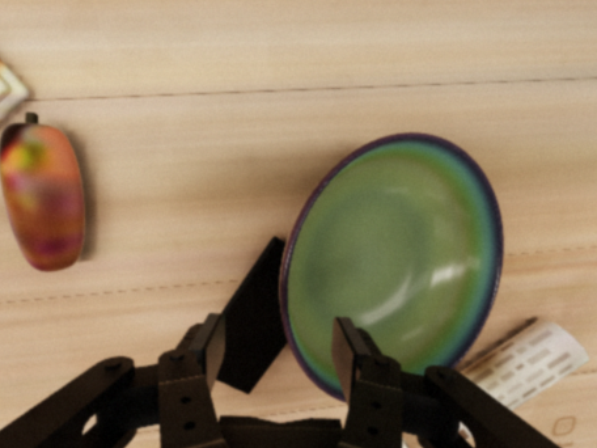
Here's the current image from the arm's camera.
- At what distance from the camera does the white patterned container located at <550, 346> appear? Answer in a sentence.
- From the viewpoint of this photo, the white patterned container located at <550, 346> is 30.4 centimetres away.
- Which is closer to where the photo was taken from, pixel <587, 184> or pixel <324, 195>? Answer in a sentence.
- Checking pixel <587, 184> against pixel <324, 195>, the one with less depth is pixel <324, 195>.
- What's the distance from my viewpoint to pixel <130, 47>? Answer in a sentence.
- From where the picture was taken, pixel <130, 47> is about 22.4 centimetres away.
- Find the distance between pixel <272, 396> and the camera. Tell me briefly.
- The depth at pixel <272, 396> is 30.9 centimetres.
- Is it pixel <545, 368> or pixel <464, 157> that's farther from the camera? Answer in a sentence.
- Between pixel <545, 368> and pixel <464, 157>, the more distant from the lens is pixel <545, 368>.
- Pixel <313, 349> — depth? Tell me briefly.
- The z-distance from the camera to pixel <313, 349> is 22.8 centimetres.
